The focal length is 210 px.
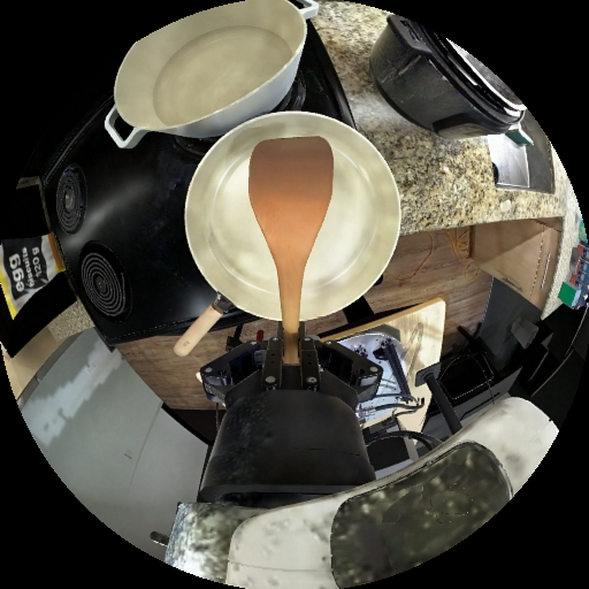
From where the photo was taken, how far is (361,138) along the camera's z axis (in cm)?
19.0

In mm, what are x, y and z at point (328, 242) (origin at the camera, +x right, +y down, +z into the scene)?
(52, -80, 306)

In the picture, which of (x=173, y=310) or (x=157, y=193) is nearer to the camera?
(x=157, y=193)

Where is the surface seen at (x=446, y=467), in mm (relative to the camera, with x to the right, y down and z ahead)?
(24, 28, 18)

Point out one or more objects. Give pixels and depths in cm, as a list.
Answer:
- cabinet door (517,264): 69.5 cm
- wooden utensil (299,213): 19.1 cm

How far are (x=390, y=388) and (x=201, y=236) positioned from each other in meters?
0.611

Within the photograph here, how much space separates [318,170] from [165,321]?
414 mm

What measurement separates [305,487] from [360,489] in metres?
0.027

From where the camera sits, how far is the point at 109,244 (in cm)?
29.9

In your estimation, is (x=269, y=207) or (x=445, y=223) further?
(x=445, y=223)

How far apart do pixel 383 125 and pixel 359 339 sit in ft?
1.448

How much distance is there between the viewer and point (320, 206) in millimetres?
188

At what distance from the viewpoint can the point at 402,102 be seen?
0.647 ft

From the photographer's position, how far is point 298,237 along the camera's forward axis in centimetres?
19.3

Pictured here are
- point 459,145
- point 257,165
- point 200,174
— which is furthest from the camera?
point 459,145

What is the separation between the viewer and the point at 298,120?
0.191 meters

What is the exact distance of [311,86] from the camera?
19.5 centimetres

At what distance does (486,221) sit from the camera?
0.332 metres
